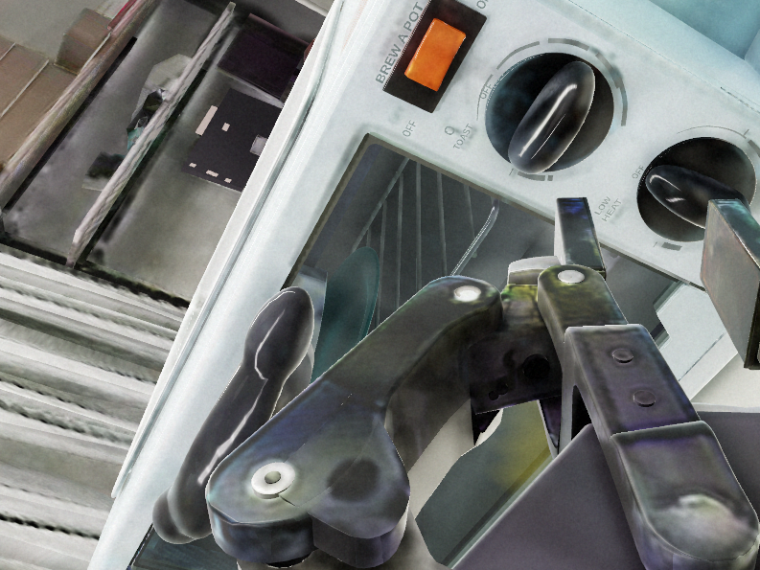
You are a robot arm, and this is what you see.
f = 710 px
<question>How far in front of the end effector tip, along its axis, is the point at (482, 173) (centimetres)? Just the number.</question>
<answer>4.5</answer>
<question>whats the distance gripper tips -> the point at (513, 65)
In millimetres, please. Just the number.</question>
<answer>60</answer>
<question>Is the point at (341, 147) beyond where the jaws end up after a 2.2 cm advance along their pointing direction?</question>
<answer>yep</answer>
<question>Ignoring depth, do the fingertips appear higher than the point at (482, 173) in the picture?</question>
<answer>nope</answer>
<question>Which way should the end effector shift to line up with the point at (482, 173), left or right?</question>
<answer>left</answer>
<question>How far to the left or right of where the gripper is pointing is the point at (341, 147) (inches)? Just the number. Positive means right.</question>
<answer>-3.2</answer>
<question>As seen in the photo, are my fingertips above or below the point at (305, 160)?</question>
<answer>below</answer>
